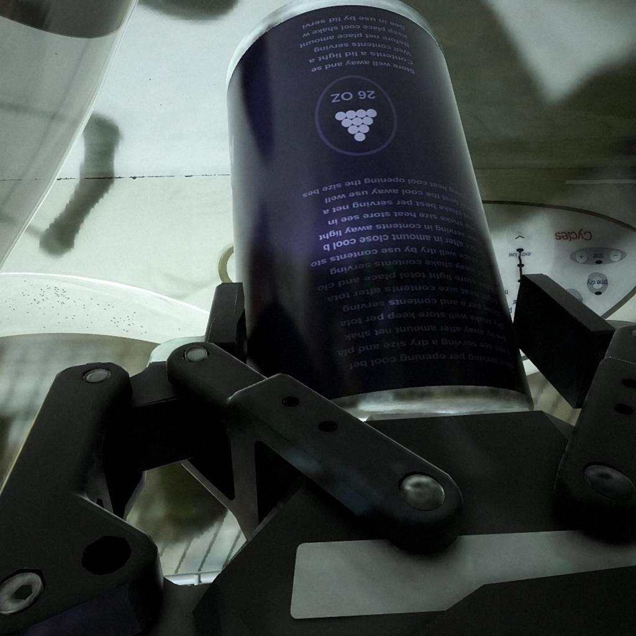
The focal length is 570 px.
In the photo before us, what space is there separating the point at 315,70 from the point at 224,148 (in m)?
0.26

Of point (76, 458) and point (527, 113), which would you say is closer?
point (76, 458)

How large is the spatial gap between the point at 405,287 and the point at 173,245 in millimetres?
327

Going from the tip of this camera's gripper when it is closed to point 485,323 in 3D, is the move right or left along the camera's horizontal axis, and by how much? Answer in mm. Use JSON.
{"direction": "right", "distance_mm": 25}

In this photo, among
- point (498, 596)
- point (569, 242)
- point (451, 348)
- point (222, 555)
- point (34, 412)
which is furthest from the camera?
point (34, 412)

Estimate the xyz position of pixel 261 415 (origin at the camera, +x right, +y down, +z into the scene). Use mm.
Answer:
(-9, 15, 91)

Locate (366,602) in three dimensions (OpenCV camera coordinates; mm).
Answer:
(6, 33, 67)

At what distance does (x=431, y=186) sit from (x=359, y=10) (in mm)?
68

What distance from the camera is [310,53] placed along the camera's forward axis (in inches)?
6.97

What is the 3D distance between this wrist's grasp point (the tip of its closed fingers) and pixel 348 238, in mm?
30

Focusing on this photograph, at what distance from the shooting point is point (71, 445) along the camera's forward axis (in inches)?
3.53

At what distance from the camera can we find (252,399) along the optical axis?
0.09 metres

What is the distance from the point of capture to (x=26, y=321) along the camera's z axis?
0.49m

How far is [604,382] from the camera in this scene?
9.8 cm

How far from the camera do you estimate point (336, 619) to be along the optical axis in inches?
2.58

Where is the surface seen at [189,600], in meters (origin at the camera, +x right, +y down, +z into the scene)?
(-0.017, 0.037, 0.075)

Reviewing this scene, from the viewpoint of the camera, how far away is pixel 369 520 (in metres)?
0.08

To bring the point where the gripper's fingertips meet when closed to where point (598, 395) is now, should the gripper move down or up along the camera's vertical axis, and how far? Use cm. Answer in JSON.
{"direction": "down", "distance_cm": 2.0}

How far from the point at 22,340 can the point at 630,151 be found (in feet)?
2.40

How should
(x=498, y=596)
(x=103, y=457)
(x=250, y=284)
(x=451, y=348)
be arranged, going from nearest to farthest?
(x=498, y=596) → (x=103, y=457) → (x=451, y=348) → (x=250, y=284)

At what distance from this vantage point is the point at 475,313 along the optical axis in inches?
5.77

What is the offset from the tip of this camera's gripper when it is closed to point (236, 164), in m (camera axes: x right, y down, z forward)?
(-0.045, -0.044, 0.015)

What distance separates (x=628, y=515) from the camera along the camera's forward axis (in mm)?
73

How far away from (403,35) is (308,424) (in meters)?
0.15

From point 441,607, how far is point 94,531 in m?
0.04

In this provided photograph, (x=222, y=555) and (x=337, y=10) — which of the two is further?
(x=222, y=555)

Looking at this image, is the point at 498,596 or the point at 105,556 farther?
the point at 105,556
